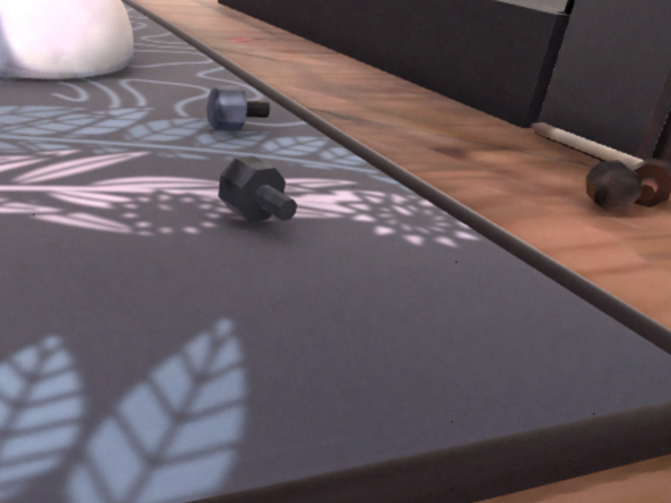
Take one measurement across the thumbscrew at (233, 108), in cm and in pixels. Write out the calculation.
Real size ~ 1.5 cm
Opposite edges: (206, 108), (269, 108)
Size in the image = 269 - 206 = 63 px
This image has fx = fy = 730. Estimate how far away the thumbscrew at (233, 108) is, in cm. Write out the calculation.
Depth = focal length * real size / size in the image = 730 * 1.5 / 63 = 17.4 cm
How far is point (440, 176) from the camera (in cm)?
17.5
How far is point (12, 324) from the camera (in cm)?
9.3
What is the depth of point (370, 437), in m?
0.08
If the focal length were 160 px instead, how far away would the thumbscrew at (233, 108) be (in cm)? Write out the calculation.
Depth = focal length * real size / size in the image = 160 * 1.5 / 63 = 3.8 cm
